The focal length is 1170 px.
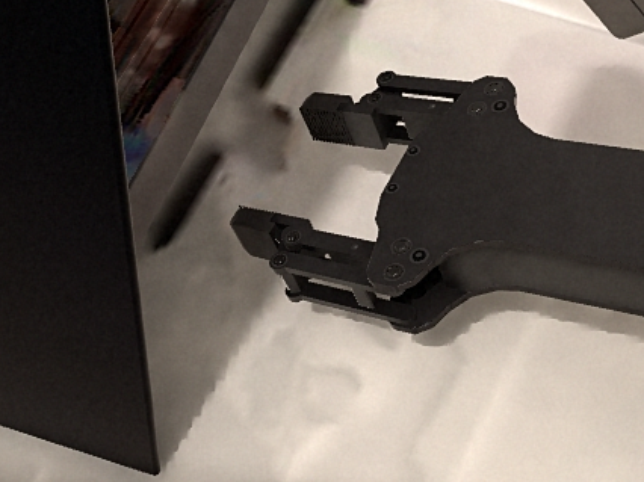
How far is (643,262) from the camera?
0.33 metres

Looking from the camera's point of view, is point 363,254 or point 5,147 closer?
point 5,147

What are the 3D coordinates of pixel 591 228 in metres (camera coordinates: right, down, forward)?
(0.078, -0.003, 0.340)

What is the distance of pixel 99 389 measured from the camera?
0.35 metres

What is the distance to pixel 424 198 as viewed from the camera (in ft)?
1.21

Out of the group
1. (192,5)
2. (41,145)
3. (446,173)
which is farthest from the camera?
(446,173)

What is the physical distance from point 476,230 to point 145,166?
0.10 m

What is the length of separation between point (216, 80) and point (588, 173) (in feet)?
0.38

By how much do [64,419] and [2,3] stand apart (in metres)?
0.18

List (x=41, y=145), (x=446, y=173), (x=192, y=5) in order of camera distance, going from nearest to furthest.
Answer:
(x=41, y=145) < (x=192, y=5) < (x=446, y=173)

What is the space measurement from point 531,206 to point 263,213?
0.09 metres

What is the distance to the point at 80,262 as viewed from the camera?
294 millimetres

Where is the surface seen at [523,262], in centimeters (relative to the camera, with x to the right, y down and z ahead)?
(6.0, 0.6, 35.1)

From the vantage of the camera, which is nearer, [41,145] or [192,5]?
[41,145]

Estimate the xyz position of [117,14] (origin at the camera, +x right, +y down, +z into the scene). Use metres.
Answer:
(-0.061, -0.068, 0.348)

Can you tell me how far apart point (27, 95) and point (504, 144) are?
0.17 metres

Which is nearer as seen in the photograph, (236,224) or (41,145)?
(41,145)

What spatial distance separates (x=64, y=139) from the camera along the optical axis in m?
0.26

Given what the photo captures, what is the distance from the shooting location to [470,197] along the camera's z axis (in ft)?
1.19

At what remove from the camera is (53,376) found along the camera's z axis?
0.35 meters

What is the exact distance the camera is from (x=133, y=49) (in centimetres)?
33.5

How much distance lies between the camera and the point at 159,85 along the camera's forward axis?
12.90 inches

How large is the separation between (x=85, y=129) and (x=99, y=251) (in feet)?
0.15
